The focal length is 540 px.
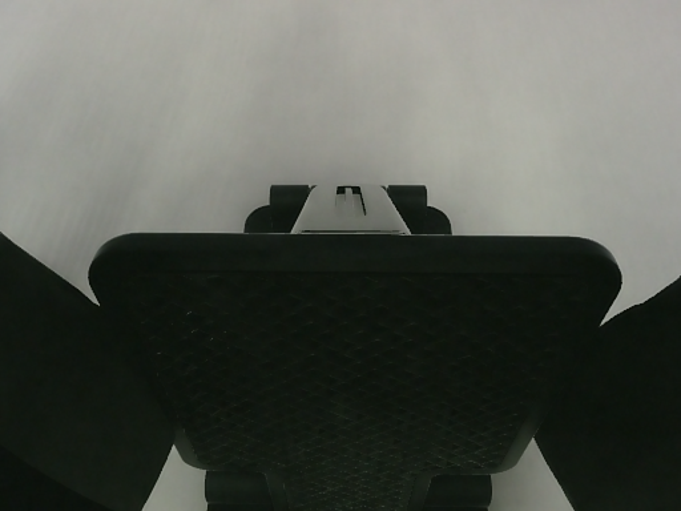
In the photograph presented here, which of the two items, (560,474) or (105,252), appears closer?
(105,252)

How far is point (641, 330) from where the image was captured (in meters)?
0.07

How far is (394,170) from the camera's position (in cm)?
22.0

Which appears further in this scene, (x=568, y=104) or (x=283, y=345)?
(x=568, y=104)

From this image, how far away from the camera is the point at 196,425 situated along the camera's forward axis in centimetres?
9.8

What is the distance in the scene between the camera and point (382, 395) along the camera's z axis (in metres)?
0.09

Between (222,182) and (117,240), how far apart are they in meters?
0.15

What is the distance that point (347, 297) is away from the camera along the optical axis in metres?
0.07

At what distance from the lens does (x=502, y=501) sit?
0.15 m

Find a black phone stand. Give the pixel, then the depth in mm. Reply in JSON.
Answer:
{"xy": [273, 333], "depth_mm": 76}

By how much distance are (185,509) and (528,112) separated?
0.21m

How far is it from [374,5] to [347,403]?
24.6 centimetres

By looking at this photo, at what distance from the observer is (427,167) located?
8.71 inches

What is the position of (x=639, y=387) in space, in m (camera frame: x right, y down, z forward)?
(0.037, 0.016, 0.066)

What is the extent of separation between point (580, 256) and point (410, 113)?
0.18 m

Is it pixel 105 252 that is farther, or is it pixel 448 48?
pixel 448 48

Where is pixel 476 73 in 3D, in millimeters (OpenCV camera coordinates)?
(64, -86, 253)

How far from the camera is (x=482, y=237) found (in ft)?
0.22
